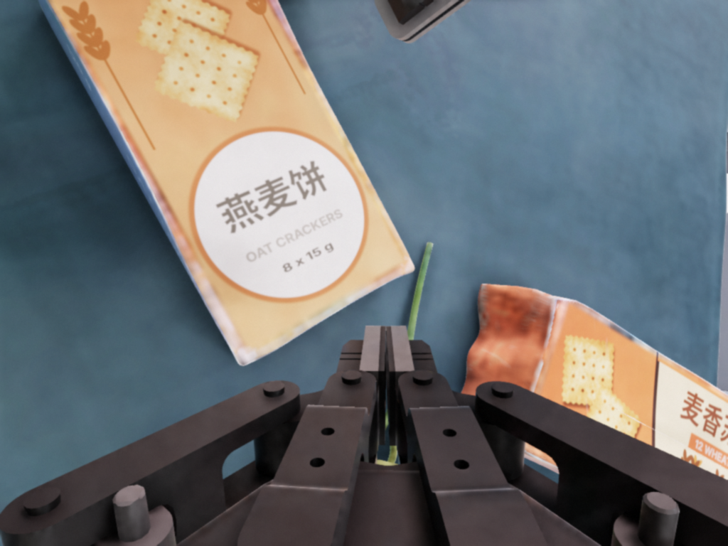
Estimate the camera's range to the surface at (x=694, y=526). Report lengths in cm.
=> 7.4 centimeters.
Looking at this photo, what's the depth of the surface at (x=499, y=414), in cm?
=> 10.3 centimeters.
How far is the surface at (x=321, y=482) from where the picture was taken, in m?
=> 0.073 meters.
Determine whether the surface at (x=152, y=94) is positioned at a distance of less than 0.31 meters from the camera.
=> Yes.
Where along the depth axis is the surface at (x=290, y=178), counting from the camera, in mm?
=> 219 millimeters.
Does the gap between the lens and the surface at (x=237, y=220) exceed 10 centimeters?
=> Yes.
